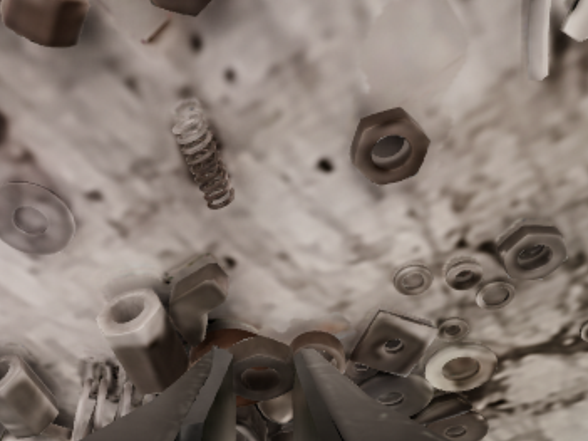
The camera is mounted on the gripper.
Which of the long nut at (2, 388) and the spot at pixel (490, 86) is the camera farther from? the long nut at (2, 388)
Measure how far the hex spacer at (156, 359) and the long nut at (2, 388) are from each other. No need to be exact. 5 centimeters
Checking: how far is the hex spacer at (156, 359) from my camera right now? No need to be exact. 12 centimeters
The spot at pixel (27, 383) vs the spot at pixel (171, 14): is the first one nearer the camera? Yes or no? no
